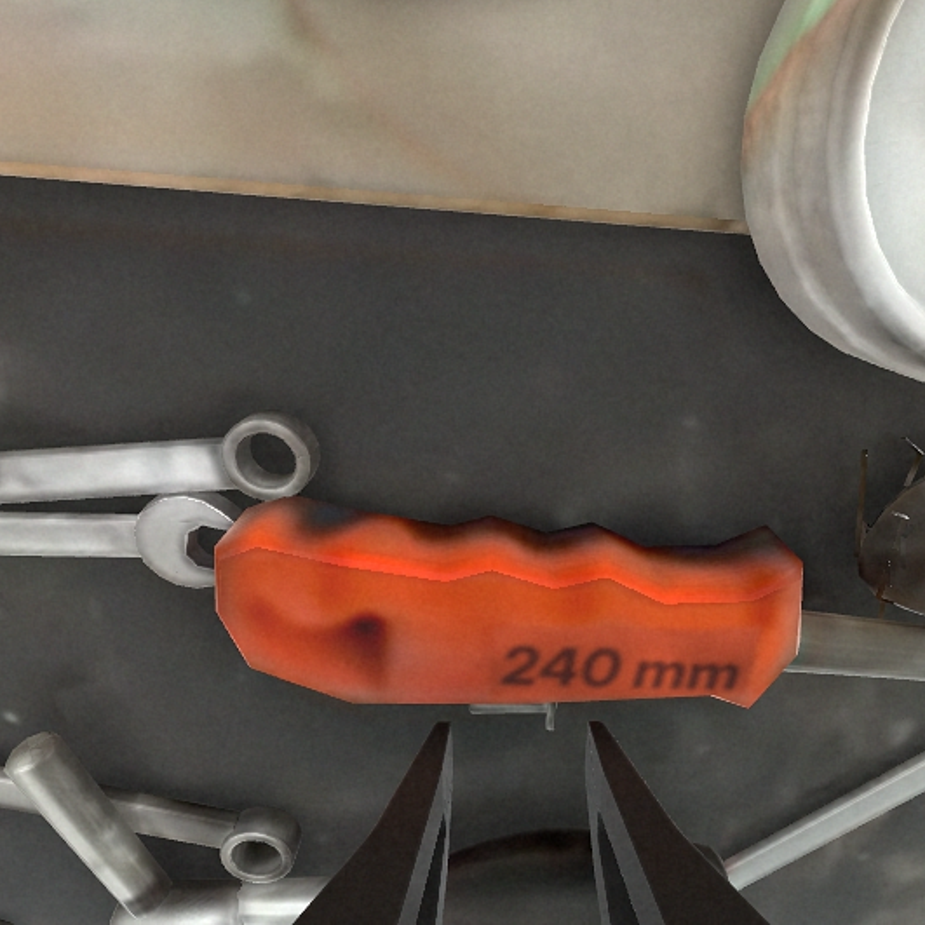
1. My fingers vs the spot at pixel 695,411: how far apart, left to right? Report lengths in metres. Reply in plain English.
The horizontal offset in the image from the tool tip to the spot at pixel 695,411 is 0.032 m right.
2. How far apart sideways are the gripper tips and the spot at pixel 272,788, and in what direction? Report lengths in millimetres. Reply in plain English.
Measured sideways from the fingers, the position of the spot at pixel 272,788 is 57 mm left.
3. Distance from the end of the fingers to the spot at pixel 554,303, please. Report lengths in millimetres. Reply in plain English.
The distance separating the spot at pixel 554,303 from the fingertips is 89 mm.
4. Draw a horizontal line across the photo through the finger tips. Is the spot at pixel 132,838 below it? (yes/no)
Yes.
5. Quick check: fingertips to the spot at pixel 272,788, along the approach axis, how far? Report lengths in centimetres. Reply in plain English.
The remaining forward travel before the fingers are even with the spot at pixel 272,788 is 0.9 cm.
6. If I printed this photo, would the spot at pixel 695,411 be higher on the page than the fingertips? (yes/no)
Yes.
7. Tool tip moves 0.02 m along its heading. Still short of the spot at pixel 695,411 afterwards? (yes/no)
No
